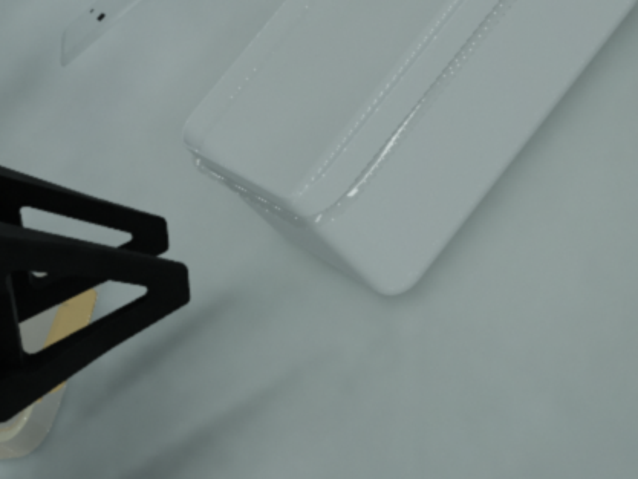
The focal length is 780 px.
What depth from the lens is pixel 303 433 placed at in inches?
11.65

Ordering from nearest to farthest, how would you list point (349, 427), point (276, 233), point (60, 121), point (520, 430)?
1. point (520, 430)
2. point (349, 427)
3. point (276, 233)
4. point (60, 121)

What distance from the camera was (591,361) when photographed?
0.25 m

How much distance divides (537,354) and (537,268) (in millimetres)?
34

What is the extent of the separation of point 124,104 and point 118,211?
0.26 m

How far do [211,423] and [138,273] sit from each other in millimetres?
91

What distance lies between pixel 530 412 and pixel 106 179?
353mm

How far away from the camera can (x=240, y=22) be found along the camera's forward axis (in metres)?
0.53

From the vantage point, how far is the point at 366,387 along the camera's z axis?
0.29 meters

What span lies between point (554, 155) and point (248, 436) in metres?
0.16

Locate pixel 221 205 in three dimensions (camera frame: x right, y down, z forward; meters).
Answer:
(-0.052, -0.018, 0.419)

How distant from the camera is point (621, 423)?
23.0cm

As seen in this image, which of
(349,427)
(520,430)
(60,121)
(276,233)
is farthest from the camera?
(60,121)

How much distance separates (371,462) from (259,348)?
85 millimetres

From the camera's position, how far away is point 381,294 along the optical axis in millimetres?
314

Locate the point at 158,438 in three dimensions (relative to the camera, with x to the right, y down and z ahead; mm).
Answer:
(-71, 88, 342)

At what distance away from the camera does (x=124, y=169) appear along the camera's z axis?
0.51 meters

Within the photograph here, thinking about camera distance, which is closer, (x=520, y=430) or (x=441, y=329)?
(x=520, y=430)

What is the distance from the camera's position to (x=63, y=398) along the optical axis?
40.2cm

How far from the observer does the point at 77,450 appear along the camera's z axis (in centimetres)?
37.1

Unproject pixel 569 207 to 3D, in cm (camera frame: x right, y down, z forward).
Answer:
(9.0, -1.1, 28.5)

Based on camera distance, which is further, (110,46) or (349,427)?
(110,46)

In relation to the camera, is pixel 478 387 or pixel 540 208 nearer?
pixel 478 387
